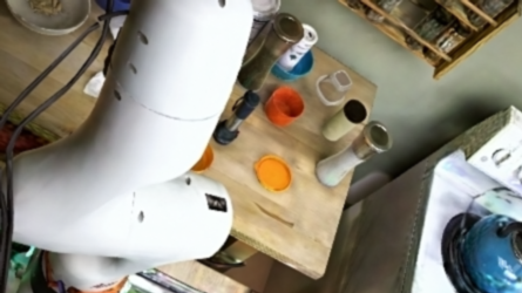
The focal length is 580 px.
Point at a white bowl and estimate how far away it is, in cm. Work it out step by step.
Position in the image: (63, 20)
Edge pixels: (15, 17), (87, 17)
Apparent size = 87 - 15 = 72 px
Physical size ≈ 12.0 cm
Distance from the camera = focal length × physical size / apparent size = 580 × 12.0 / 72 = 96.7 cm
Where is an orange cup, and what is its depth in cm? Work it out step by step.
Position in the image: (280, 103)
Edge pixels: (269, 120), (297, 92)
Apparent size = √((297 - 269)² + (120 - 92)²) = 40 px
Physical size ≈ 8.5 cm
Distance from the camera = focal length × physical size / apparent size = 580 × 8.5 / 40 = 123.2 cm
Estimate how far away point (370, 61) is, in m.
1.403
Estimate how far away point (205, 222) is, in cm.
64.4
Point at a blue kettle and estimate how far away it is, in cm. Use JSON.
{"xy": [487, 247], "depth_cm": 127.8}
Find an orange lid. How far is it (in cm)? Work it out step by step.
Position in the image: (270, 172)
Edge pixels: (259, 159), (287, 187)
Apparent size = √((287 - 259)² + (187 - 159)²) = 40 px
Physical size ≈ 7.9 cm
Distance from the camera = focal length × physical size / apparent size = 580 × 7.9 / 40 = 114.5 cm
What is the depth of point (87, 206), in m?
0.561
